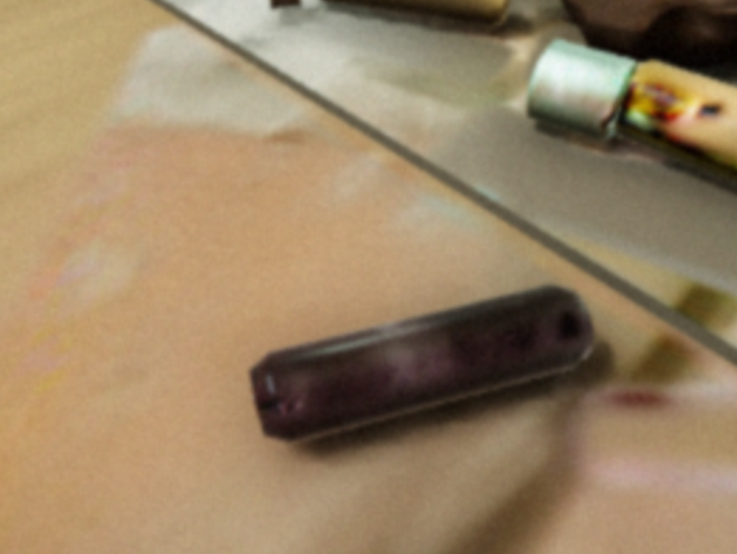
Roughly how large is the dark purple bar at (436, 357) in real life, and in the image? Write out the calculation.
Physical span: about 4.5 cm
Endpoints: (254, 404), (592, 319)
Apparent span = sqrt((592 - 254)^2 + (404 - 319)^2) = 349 px
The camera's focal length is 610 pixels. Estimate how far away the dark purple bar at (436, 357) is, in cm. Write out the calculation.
Depth = focal length * physical span / apparent span = 610 * 4.5 / 349 = 7.9 cm
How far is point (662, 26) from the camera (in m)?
0.127
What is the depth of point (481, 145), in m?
0.119
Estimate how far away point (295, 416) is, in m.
0.073
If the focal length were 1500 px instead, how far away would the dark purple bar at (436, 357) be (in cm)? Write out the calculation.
Depth = focal length * physical span / apparent span = 1500 * 4.5 / 349 = 19.3 cm
